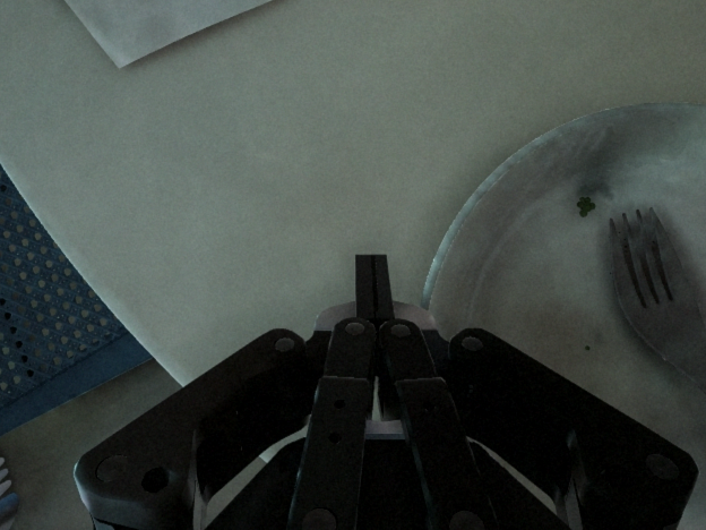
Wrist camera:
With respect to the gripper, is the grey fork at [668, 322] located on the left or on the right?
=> right
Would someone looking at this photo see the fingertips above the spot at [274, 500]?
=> yes
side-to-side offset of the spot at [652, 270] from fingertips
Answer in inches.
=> right: 4.4
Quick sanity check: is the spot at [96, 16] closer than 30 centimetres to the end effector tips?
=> yes
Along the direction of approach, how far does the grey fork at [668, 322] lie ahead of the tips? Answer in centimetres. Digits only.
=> 0.6
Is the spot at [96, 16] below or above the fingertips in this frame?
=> above
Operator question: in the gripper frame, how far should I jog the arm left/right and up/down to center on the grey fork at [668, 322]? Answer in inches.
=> right: 4.6, down: 1.0
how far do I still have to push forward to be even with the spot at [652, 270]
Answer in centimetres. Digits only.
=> 2.0
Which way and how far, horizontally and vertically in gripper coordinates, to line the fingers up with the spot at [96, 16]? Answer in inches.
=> left: 4.7, up: 3.1
